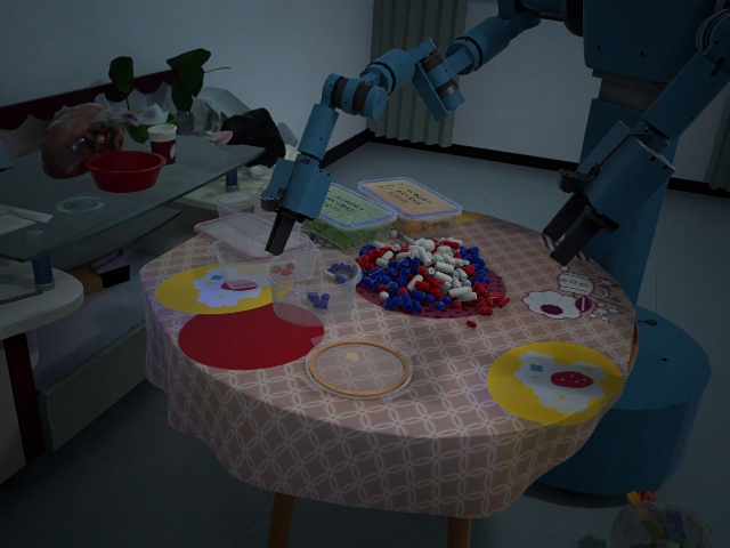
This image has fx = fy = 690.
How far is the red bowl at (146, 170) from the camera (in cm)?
147.0
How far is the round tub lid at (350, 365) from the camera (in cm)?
98.7
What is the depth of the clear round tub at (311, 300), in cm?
109.2
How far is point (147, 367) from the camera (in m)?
1.144
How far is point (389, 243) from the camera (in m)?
1.414
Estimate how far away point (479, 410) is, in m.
0.912
